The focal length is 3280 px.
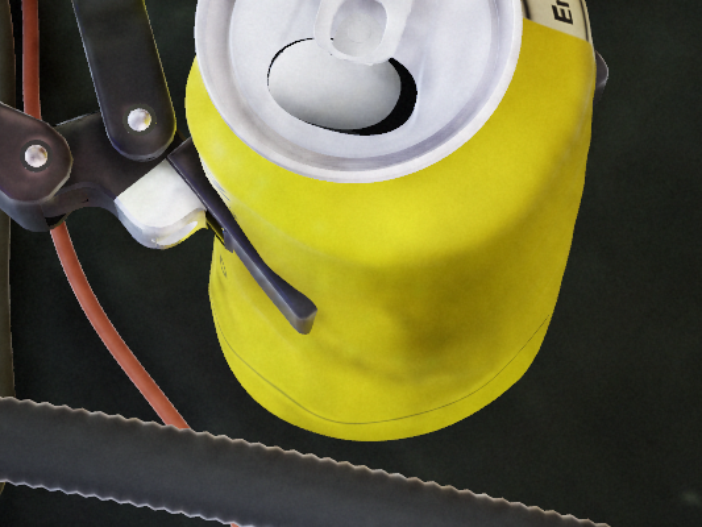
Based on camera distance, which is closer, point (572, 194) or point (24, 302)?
point (572, 194)

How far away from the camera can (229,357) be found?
2.066 ft

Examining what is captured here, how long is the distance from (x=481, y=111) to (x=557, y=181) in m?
0.026

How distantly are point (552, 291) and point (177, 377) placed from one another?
11.7 centimetres

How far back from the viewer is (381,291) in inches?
21.84

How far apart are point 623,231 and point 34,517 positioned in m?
0.139

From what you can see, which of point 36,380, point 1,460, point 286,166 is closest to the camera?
point 1,460

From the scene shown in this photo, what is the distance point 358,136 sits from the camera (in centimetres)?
53.8

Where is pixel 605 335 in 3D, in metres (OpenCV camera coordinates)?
(0.054, 0.015, 0.692)

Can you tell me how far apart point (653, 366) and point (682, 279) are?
0.071ft

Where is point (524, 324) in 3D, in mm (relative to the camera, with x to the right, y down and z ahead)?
(31, 11, 594)

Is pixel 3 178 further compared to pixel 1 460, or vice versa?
pixel 3 178

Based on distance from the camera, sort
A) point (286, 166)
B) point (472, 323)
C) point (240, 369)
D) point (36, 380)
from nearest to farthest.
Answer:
point (286, 166) < point (472, 323) < point (240, 369) < point (36, 380)

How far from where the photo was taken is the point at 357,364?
58.7 cm

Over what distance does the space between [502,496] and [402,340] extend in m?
0.114

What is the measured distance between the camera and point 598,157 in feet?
2.339

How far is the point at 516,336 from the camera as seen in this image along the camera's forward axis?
1.952 ft

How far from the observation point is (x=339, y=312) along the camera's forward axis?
1.868ft

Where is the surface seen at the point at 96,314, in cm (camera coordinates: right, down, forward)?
(-5.3, 1.1, 68.2)

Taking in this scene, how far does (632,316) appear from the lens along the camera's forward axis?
69.3 centimetres

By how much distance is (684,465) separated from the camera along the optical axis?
26.60 inches

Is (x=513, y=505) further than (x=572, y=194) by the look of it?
No
